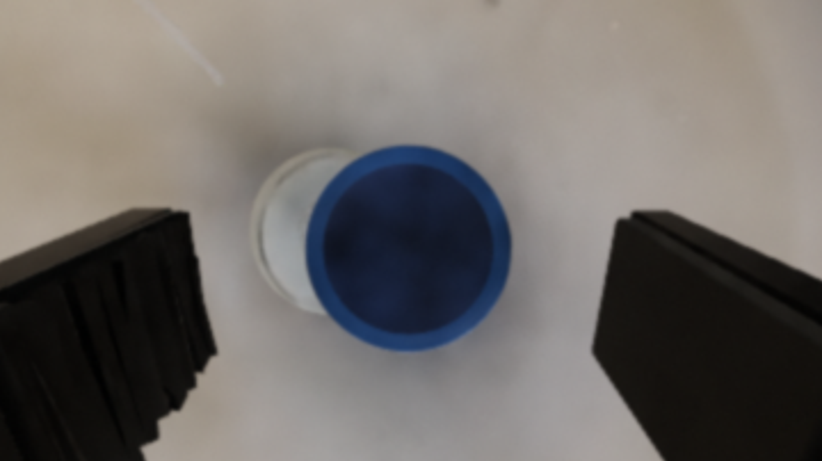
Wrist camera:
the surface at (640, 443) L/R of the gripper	right
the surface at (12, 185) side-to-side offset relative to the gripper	0.14 metres left
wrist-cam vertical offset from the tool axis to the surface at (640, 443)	0.09 metres down
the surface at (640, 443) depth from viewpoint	0.18 metres
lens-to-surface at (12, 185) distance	0.16 metres
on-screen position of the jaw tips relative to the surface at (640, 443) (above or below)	above
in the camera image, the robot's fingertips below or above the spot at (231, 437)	above
